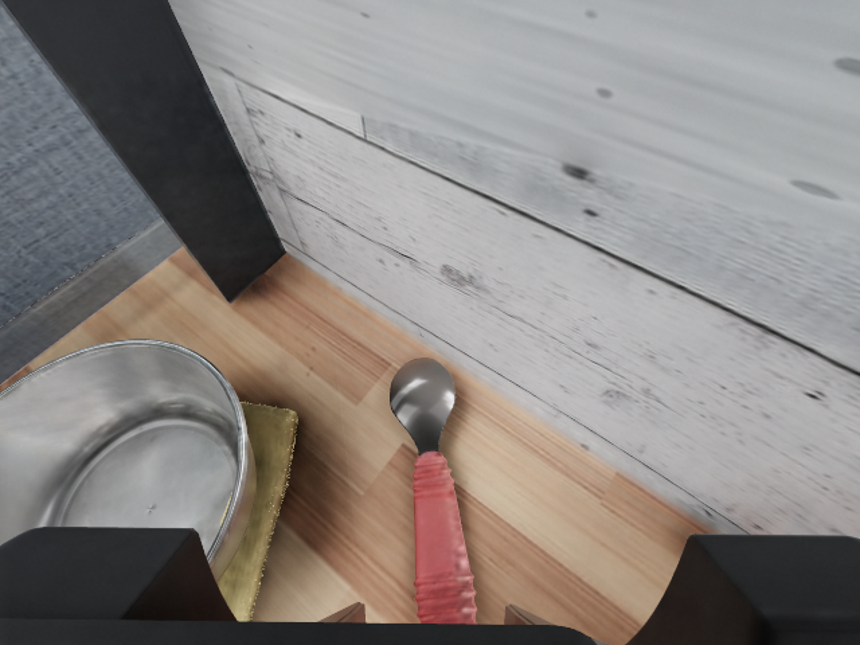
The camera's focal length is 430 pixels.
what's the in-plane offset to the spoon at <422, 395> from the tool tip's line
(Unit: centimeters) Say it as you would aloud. Left by one centimetre, up by four centimetres
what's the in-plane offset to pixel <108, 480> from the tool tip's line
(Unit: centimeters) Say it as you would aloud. Left by fifteen centimetres, up by zero centimetres
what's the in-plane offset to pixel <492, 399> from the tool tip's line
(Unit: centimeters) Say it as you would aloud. Right by three centimetres, up by three centimetres
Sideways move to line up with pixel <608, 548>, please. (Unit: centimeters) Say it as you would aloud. Right by seven centimetres
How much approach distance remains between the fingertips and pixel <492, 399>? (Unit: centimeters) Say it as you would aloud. Ten centimetres
